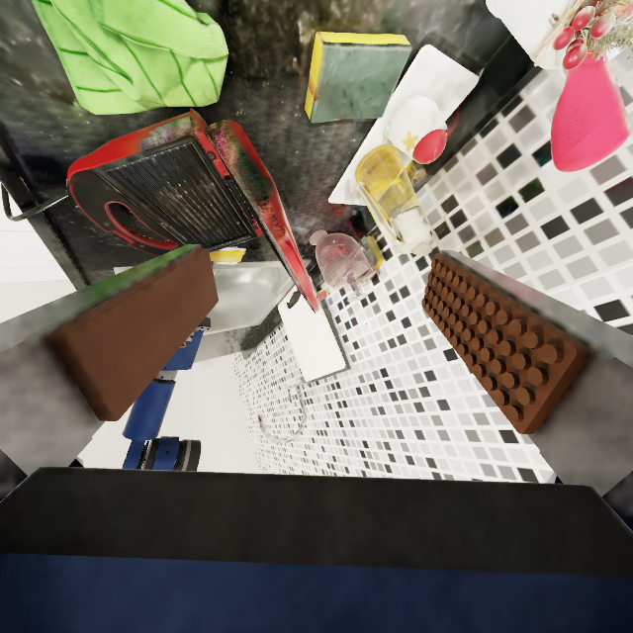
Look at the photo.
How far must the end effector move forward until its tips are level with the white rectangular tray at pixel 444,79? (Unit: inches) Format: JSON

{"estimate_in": 14.8}

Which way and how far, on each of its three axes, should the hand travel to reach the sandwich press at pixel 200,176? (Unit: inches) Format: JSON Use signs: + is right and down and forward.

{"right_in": -6.2, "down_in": -1.3, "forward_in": 10.6}

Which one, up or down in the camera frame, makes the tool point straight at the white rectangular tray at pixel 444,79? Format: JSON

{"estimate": "up"}

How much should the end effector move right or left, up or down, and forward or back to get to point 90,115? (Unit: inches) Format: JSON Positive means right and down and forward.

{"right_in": -9.6, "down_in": -3.5, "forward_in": 9.0}

